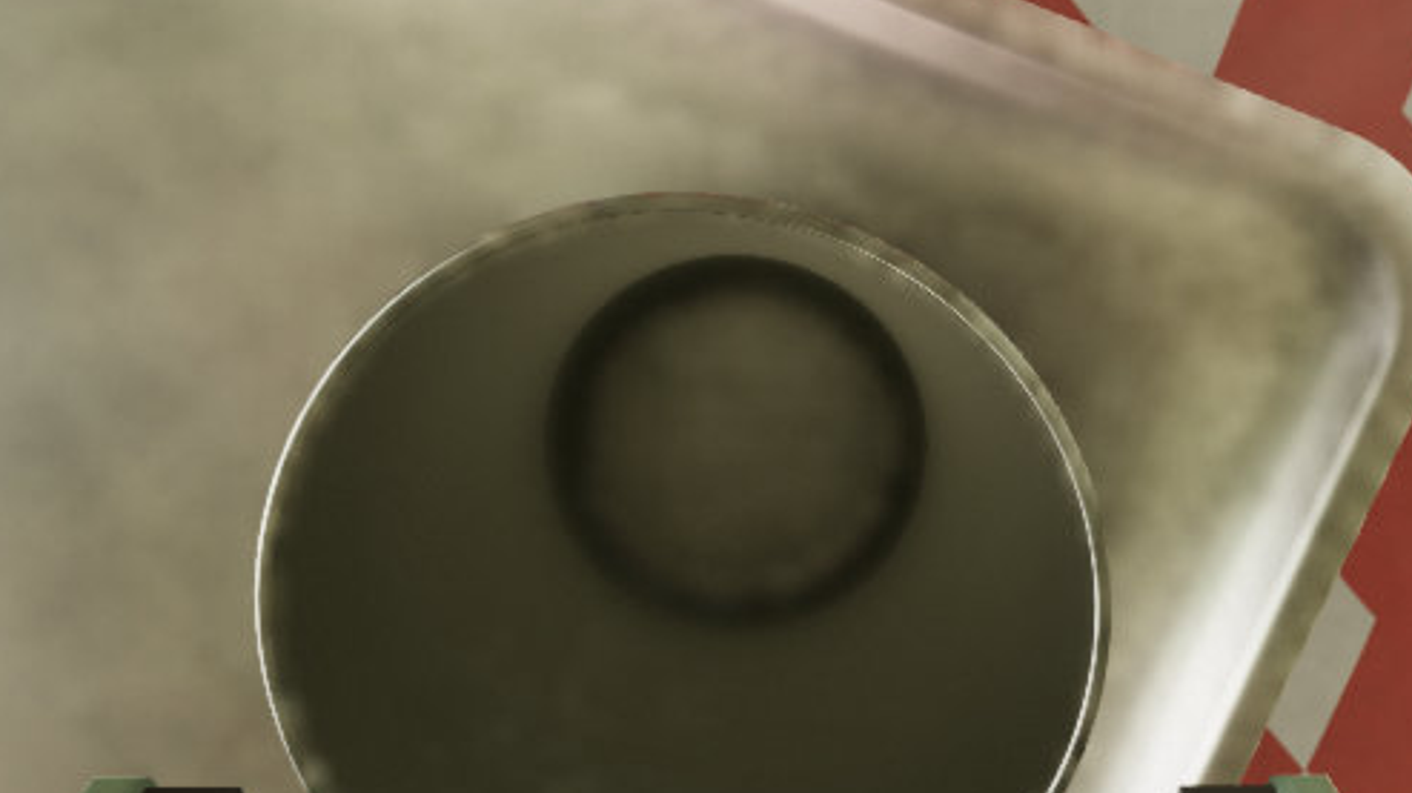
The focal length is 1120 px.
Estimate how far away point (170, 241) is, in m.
0.158
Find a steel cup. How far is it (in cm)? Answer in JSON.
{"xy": [648, 645], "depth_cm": 14.8}
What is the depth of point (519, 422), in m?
0.142
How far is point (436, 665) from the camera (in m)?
0.113
